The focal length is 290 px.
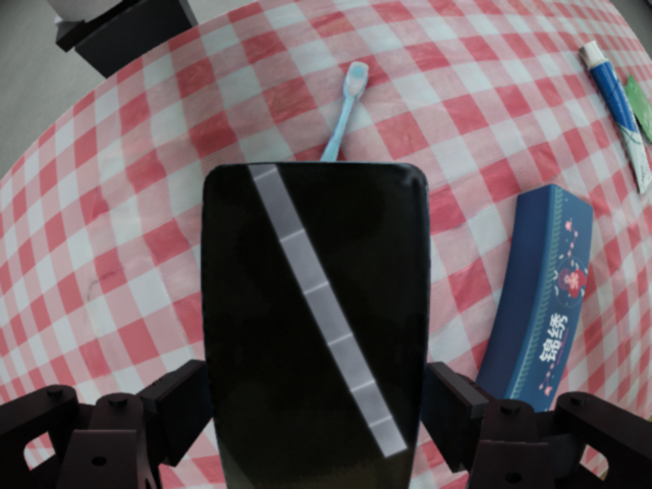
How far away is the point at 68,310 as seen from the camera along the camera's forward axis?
0.583ft

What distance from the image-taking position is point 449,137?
0.193m

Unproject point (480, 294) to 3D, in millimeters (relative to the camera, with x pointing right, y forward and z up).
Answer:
(112, 187, -37)

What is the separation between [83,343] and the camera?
176 millimetres

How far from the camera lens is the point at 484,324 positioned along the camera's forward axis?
18.6 cm

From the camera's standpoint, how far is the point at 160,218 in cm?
18.4

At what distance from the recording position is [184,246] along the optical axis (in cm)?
18.4

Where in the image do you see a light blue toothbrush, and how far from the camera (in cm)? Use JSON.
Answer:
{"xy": [356, 89], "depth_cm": 18.1}

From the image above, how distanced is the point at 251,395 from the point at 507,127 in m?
0.256

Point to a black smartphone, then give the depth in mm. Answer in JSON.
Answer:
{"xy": [323, 374], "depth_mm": 85}

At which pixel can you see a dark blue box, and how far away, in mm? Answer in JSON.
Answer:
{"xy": [508, 370], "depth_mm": 150}

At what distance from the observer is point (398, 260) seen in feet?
0.288

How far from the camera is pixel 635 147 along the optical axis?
185 mm

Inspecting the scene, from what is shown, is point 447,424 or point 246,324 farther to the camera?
point 246,324

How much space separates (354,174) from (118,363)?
22.9cm

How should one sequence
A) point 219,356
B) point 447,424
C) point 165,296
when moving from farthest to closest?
point 165,296 → point 219,356 → point 447,424

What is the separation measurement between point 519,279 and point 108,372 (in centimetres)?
32.6

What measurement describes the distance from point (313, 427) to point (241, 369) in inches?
1.23

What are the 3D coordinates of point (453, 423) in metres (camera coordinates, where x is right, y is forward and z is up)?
(0.033, 0.060, -0.047)

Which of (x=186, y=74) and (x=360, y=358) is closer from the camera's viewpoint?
(x=360, y=358)
